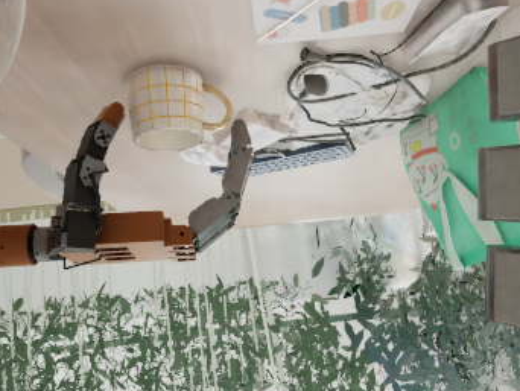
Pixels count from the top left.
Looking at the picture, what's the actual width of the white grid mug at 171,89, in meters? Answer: ~0.115 m
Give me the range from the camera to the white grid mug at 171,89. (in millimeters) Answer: ~537 mm
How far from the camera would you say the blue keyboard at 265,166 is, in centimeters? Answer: ~95.6 cm
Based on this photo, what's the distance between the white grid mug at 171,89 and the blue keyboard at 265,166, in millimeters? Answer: ~437 mm
